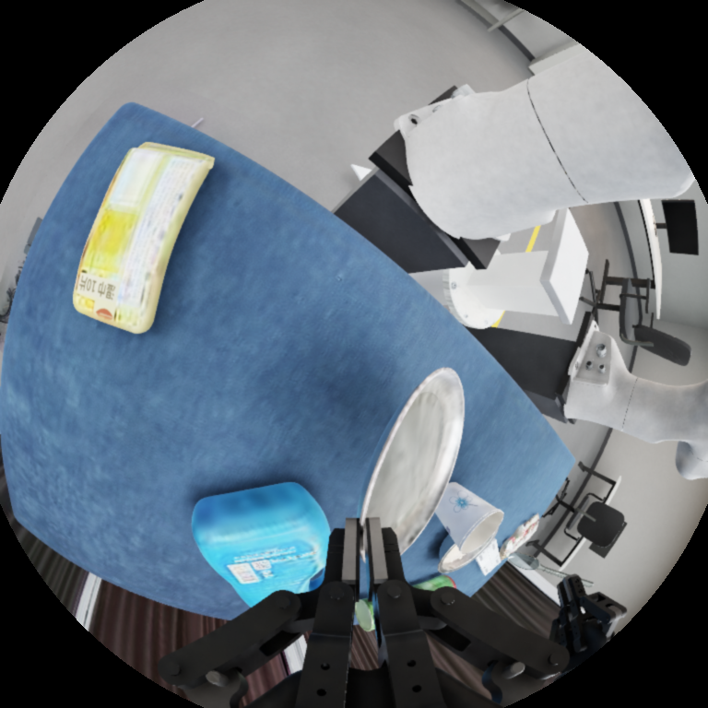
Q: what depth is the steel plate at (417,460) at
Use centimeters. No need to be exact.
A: 17 centimeters
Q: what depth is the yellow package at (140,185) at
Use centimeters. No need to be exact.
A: 12 centimeters
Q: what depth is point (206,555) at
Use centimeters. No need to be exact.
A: 15 centimeters
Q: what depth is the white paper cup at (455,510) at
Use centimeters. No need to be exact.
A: 28 centimeters
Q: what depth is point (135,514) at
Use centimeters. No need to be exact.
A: 18 centimeters
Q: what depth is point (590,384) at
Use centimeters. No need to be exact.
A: 36 centimeters
